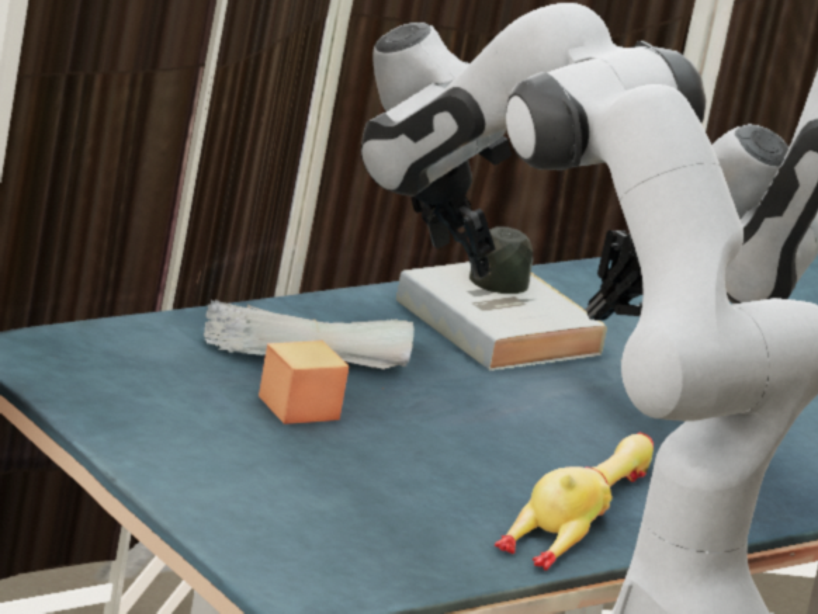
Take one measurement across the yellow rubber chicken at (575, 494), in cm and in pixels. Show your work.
Actual size ≈ 7.2 cm
Endpoints: (552, 472), (597, 516)
Size in pixels = √((597 - 552)² + (516 - 472)²) = 63 px
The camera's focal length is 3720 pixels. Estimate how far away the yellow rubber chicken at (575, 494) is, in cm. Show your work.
Distance = focal length × actual size / size in pixels = 3720 × 7.2 / 63 = 425.1 cm
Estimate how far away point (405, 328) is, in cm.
439.4
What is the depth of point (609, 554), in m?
4.08
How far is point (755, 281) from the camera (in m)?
4.22
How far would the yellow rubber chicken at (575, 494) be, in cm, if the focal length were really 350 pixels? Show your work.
Distance = focal length × actual size / size in pixels = 350 × 7.2 / 63 = 40.0 cm
